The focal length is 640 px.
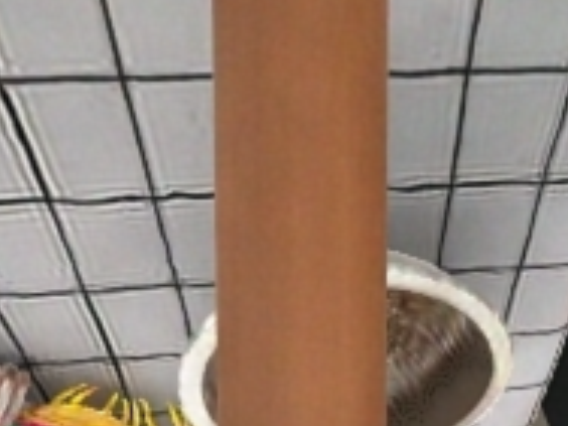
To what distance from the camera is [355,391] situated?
0.09 metres

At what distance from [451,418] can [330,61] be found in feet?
0.74

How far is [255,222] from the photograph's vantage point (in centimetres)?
8.8

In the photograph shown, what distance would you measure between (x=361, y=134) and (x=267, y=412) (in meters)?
0.04

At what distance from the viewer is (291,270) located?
0.09 metres

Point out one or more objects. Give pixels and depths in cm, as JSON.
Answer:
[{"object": "bowl", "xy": [436, 382], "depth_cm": 28.3}]

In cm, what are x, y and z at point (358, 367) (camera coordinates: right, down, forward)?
(1.0, 2.2, 8.7)

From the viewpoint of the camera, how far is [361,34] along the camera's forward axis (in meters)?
0.09

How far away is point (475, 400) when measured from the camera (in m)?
0.26

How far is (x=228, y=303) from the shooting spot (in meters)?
0.09

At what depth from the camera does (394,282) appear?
21.0 centimetres

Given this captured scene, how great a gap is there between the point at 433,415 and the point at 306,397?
0.22 meters

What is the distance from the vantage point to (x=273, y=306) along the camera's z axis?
86mm

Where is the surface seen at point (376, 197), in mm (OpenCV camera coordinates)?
(13, -2, 92)

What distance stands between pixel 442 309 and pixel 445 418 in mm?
51

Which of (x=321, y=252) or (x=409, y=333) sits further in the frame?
(x=409, y=333)
